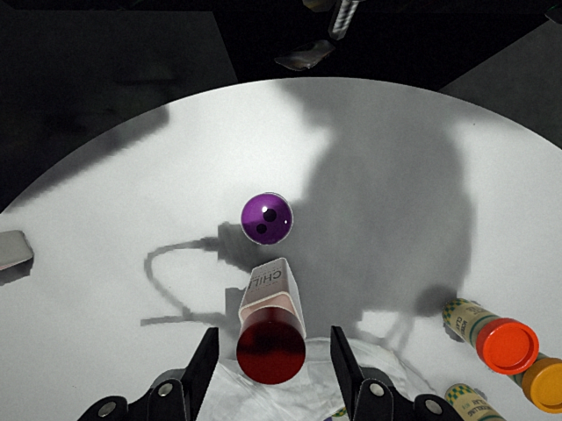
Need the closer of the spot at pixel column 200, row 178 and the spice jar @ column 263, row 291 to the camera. The spice jar @ column 263, row 291 is nearer.
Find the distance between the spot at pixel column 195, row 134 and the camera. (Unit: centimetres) Depth: 21.4 cm.
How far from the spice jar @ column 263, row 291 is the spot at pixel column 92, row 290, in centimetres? Roughly 21.5 cm in a straight line.
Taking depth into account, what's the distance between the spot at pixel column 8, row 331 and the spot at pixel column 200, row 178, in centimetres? Best guess: 28.9 cm.
